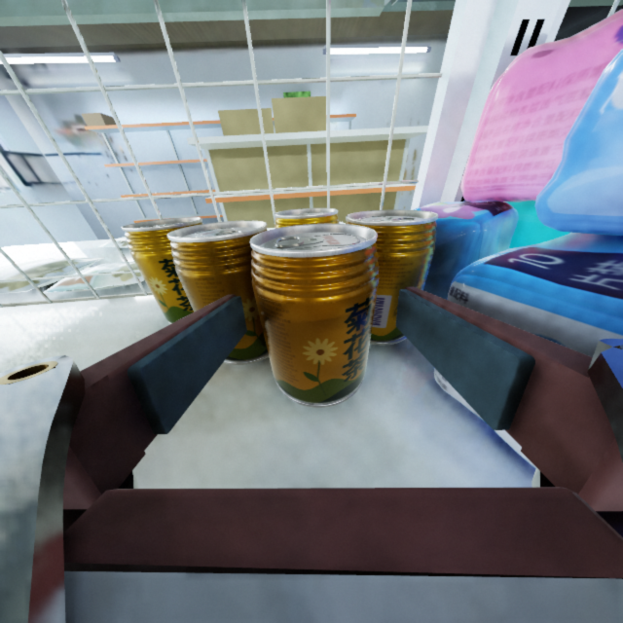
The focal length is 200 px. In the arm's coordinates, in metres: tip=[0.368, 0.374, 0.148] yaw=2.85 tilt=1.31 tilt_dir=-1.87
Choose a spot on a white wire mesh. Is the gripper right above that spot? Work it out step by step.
White wire mesh: pixel (86, 51)
Where the gripper would land: (321, 362)
Error right in the image ≈ -0.166 m
Error up in the image ≈ 0.137 m
Image right, in the arm's axes = (cos(yaw), sin(yaw)) = (cos(2.85), sin(2.85)) = (-0.958, 0.287)
Image up, in the arm's axes = (-sin(yaw), cos(yaw)) = (-0.287, -0.958)
Move = error right · image right + error up · image up = -0.166 · (-0.958, 0.287) + 0.137 · (-0.287, -0.958) = (0.120, -0.179) m
Goal = tip + move = (0.368, 0.374) + (0.120, -0.179) = (0.488, 0.195) m
Distance to move = √(0.120² + (-0.179)²) = 0.216 m
Lined up (within 0.02 m)? 0.216 ≥ 0.02, so no
